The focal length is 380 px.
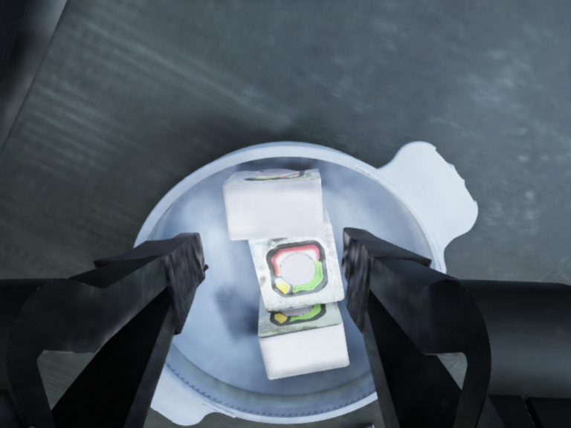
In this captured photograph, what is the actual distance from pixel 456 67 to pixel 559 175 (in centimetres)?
7.5

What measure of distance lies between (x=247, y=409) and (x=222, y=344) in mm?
35

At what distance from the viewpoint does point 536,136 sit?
0.583ft

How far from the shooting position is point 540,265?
199 mm

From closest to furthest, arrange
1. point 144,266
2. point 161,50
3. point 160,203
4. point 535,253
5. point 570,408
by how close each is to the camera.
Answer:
point 570,408
point 144,266
point 160,203
point 161,50
point 535,253

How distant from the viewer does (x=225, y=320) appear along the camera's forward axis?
0.196 meters

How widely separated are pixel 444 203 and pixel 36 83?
179 millimetres

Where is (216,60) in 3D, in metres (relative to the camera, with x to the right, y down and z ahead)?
(-0.030, -0.067, 0.166)

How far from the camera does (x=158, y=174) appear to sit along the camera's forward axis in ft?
0.598

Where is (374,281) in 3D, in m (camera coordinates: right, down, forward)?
(0.023, 0.018, 0.098)

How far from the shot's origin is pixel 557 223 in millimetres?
191

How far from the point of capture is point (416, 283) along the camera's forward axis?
77 millimetres

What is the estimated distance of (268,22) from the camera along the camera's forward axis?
0.162 meters

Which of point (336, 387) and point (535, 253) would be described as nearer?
point (336, 387)

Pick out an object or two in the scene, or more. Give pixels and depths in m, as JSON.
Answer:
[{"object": "white sushi slice", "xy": [279, 212], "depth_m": 0.144}]

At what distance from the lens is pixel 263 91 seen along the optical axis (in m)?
0.171

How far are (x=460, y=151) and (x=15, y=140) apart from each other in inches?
8.18

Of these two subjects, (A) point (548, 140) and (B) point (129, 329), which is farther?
(A) point (548, 140)
